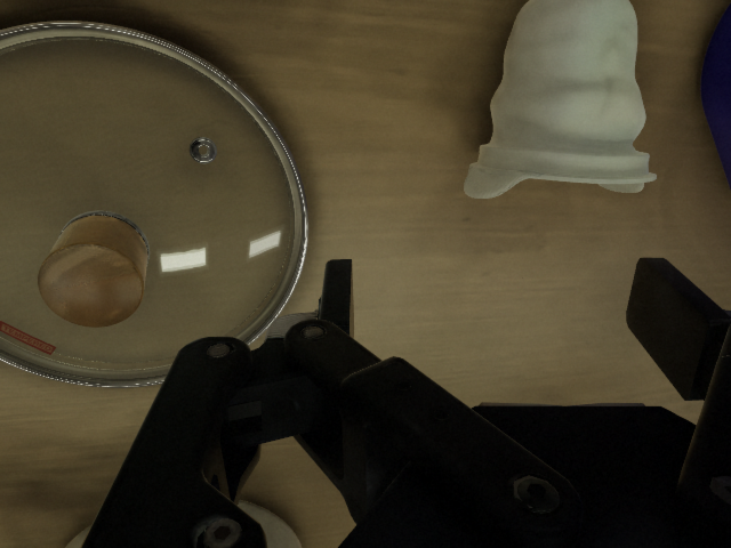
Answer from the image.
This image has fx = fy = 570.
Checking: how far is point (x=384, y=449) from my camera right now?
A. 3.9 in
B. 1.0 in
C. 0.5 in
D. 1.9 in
A.
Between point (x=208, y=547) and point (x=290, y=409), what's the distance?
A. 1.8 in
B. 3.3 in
A.
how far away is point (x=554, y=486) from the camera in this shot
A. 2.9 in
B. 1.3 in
A.
